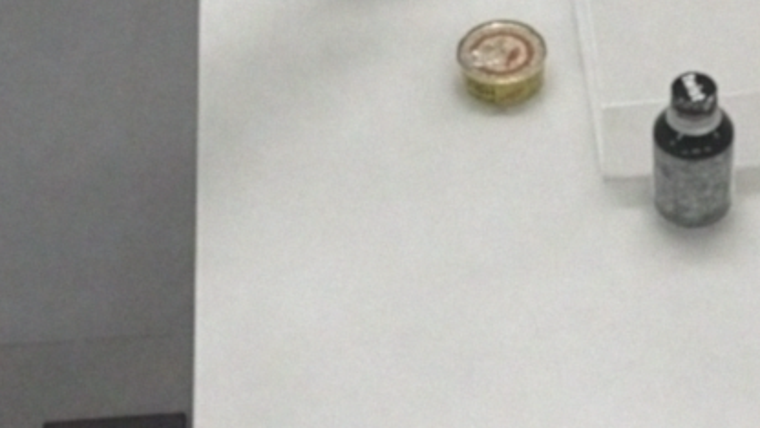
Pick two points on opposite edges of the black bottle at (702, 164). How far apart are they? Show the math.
Actual size ≈ 6.4 cm
Endpoints: (652, 164), (734, 164)
Size in the image = 734 − 652 = 82 px
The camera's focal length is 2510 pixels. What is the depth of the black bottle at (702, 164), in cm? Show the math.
Depth = focal length × actual size / size in the image = 2510 × 6.4 / 82 = 195.9 cm
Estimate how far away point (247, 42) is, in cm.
217.7
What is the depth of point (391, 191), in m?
2.043
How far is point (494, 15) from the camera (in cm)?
219.1
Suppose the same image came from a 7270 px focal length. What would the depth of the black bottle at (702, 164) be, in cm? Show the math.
Depth = focal length × actual size / size in the image = 7270 × 6.4 / 82 = 567.4 cm
